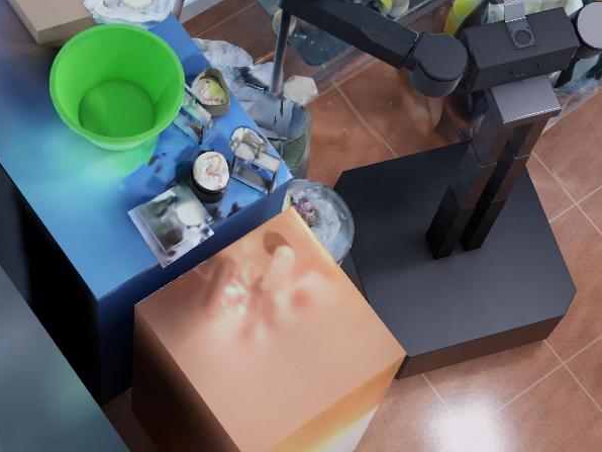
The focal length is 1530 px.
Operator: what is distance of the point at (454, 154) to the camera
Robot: Its depth is about 15.1 ft.
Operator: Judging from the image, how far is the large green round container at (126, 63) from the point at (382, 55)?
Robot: Straight line: 2.1 ft.
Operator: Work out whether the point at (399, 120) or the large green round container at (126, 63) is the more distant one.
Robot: It would be the point at (399, 120).
